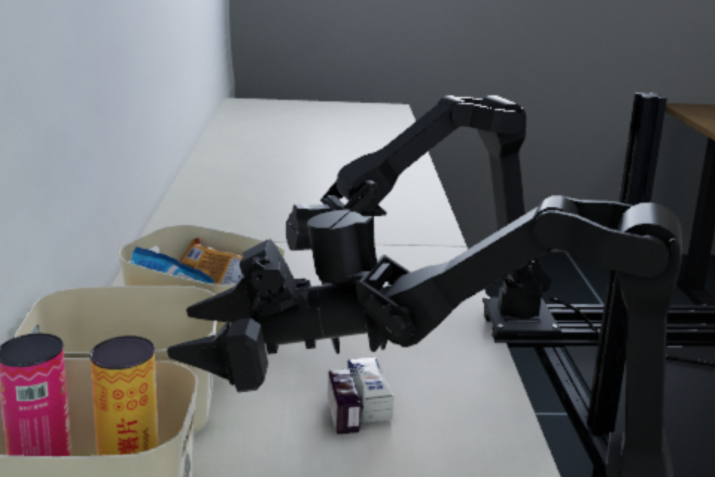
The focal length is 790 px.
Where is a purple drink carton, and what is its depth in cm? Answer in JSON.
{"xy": [350, 416], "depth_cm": 107.3}
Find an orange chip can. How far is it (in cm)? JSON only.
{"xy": [122, 362], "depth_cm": 83.8}
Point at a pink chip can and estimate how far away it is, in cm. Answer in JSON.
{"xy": [17, 364], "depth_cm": 82.3}
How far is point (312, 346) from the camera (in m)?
0.829
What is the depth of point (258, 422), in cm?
109.7
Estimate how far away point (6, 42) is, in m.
1.027
